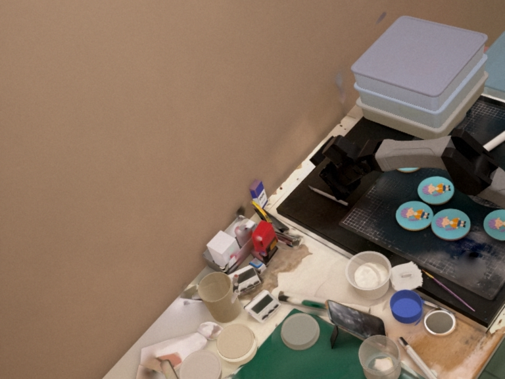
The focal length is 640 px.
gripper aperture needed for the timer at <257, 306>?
About 0.07 m, judging by the image.
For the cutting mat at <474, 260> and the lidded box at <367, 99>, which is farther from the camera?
The lidded box is the farther one.
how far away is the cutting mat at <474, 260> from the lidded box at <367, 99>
Just about 0.61 m.
